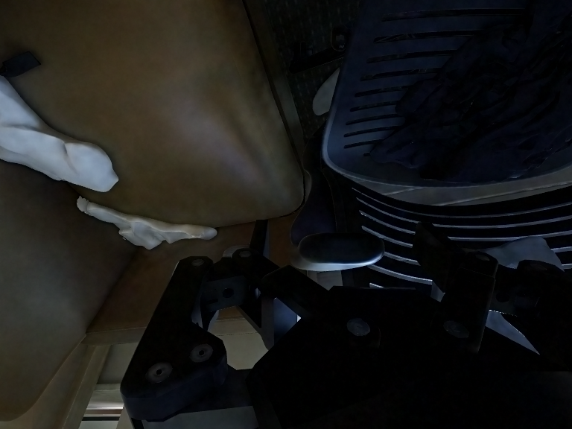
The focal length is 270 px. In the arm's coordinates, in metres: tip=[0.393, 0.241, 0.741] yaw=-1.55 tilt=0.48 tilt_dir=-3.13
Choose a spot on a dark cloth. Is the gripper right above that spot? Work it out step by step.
Dark cloth: pixel (503, 123)
Going straight down, the gripper lands: above the picture
Offset right in the picture ≈ 0.291 m
Offset up in the picture ≈ -0.085 m
Picture right, in the arm's axes = (cos(yaw), sin(yaw)) = (cos(-1.55), sin(-1.55)) = (0.021, -1.000)
Picture up, in the arm's axes = (-sin(yaw), cos(yaw)) = (1.000, 0.021)
Move = offset right × picture right + offset up × picture up = 0.291 × (0.021, -1.000) + (-0.085) × (1.000, 0.021) = (-0.079, -0.293) m
Target = tip + move = (0.393, 0.241) + (-0.079, -0.293) = (0.314, -0.052) m
Length of the move = √((-0.079)² + (-0.293)²) = 0.303 m
Lined up (within 0.02 m)? 0.303 ≥ 0.02, so no
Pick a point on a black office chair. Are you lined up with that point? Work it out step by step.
Black office chair: pixel (328, 220)
Going straight down, the gripper lands: above the picture
Offset right in the picture ≈ 0.024 m
Offset up in the picture ≈ -0.148 m
Picture right, in the arm's axes = (cos(yaw), sin(yaw)) = (cos(-1.55), sin(-1.55)) = (0.021, -1.000)
Picture up, in the arm's axes = (-sin(yaw), cos(yaw)) = (1.000, 0.021)
Move = offset right × picture right + offset up × picture up = 0.024 × (0.021, -1.000) + (-0.148) × (1.000, 0.021) = (-0.147, -0.027) m
Target = tip + move = (0.393, 0.241) + (-0.147, -0.027) = (0.246, 0.214) m
Length of the move = √((-0.147)² + (-0.027)²) = 0.149 m
Lined up (within 0.02 m)? 0.149 ≥ 0.02, so no
